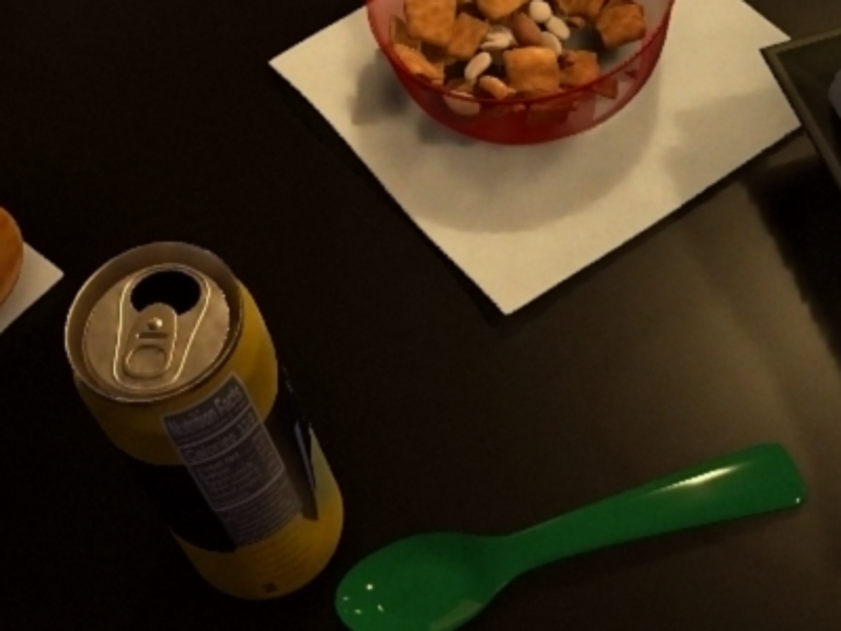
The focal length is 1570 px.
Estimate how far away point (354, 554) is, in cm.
53.0
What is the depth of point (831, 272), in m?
0.551
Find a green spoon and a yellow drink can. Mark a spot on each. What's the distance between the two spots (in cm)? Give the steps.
Green spoon: at (434, 579), depth ≈ 51.6 cm
Yellow drink can: at (257, 455), depth ≈ 45.3 cm
Offset in the image plane ≈ 8.0 cm
Depth offset = 51.6 − 45.3 = 6.3 cm
Distance = √(offset in the image plane² + depth offset²) = √(8.0² + 6.3²) = 10.2 cm
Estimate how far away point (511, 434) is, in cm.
54.3
